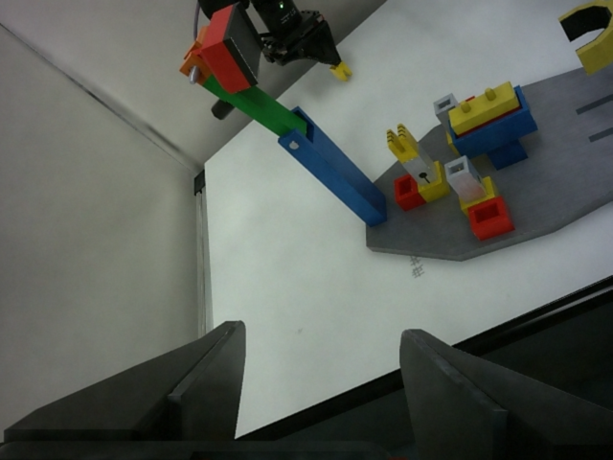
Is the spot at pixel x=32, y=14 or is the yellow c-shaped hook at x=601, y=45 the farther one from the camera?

spot at pixel x=32, y=14

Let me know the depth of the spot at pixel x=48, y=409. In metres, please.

0.076

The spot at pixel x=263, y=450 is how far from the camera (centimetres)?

6.4

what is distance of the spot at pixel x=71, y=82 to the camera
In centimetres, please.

87.6

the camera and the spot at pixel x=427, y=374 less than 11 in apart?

yes

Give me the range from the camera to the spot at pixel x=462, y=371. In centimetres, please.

10.4

